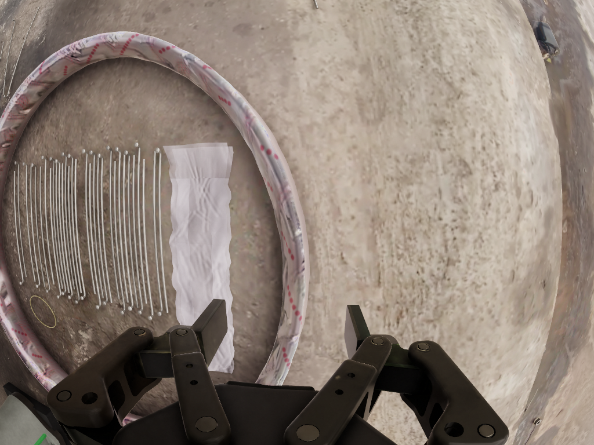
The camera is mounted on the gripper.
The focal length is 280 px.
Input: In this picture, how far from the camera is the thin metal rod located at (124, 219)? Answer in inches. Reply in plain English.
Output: The depth is 9.6 inches.
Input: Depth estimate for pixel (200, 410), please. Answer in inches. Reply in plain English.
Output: 2.4 inches or so.
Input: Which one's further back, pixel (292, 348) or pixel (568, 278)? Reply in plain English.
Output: pixel (568, 278)
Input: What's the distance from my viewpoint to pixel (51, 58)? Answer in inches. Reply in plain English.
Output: It's roughly 7.1 inches from the lens.
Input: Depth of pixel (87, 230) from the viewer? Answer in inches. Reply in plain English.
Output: I'd say 9.8 inches.
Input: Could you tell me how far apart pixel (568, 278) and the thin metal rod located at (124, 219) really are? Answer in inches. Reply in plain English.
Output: I get 21.6 inches.
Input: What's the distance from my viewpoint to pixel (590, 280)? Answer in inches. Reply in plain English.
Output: It's 10.0 inches away.
